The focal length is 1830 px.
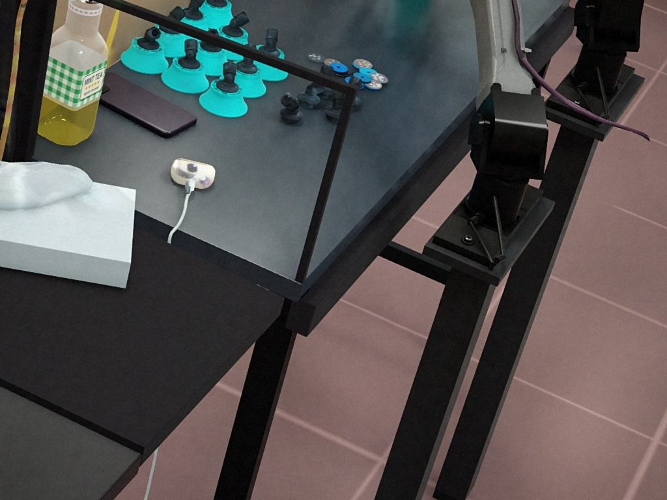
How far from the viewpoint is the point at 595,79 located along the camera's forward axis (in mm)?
2549

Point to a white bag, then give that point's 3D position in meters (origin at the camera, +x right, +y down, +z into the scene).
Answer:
(45, 187), at (-0.309, -0.067, 1.959)

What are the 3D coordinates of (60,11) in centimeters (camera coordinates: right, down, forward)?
(-32.1, -28.1, 214.8)

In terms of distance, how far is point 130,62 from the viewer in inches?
92.79

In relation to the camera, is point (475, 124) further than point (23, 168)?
Yes

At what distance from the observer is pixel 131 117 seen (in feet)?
7.34

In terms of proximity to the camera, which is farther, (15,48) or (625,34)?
(625,34)

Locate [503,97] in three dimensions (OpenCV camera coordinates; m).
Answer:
(0.201, -0.179, 2.151)

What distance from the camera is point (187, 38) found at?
2.46 m

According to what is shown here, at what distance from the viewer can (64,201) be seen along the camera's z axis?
6.486ft

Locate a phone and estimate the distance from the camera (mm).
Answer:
(165, 117), 2253 mm

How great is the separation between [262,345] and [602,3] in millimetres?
747

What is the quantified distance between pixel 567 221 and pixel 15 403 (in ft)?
3.80

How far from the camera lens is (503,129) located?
213.5 centimetres

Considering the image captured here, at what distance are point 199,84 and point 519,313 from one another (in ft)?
2.25

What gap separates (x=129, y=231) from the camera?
195.9cm

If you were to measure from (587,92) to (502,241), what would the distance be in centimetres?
50.9

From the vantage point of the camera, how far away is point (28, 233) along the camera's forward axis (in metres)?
1.91

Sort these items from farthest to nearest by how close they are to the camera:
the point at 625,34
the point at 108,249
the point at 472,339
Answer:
the point at 625,34
the point at 472,339
the point at 108,249
